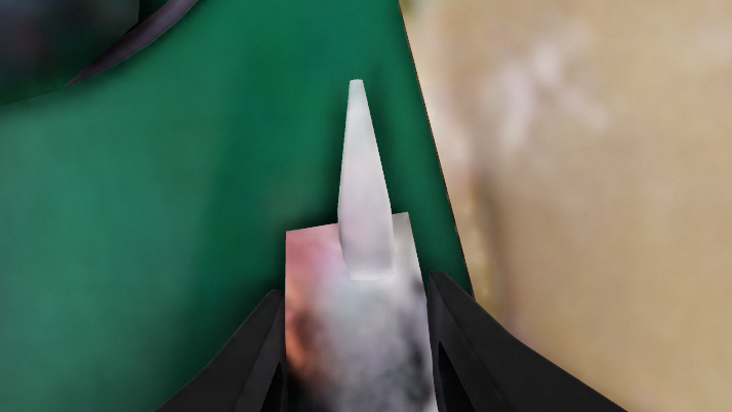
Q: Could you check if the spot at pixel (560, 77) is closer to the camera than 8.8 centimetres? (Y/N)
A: N
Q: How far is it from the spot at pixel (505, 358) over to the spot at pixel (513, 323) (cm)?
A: approx. 5.2 centimetres
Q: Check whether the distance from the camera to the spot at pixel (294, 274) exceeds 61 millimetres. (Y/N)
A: Y
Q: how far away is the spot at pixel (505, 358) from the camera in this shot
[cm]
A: approx. 7.3 centimetres
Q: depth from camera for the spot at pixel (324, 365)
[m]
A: approx. 0.105 metres
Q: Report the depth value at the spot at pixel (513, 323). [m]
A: approx. 0.123 metres
